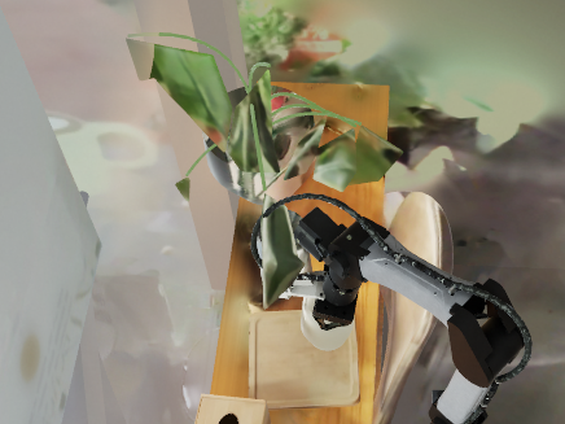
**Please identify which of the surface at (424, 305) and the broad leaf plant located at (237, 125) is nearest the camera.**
surface at (424, 305)

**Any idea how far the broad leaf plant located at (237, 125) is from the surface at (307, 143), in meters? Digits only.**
0.12

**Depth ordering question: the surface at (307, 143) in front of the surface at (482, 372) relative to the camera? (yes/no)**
no

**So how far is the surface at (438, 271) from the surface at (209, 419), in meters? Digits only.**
0.51

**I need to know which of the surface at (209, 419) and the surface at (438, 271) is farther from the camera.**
surface at (209, 419)

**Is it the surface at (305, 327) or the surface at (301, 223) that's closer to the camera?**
surface at (301, 223)

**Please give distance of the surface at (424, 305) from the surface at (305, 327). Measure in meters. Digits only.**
0.41

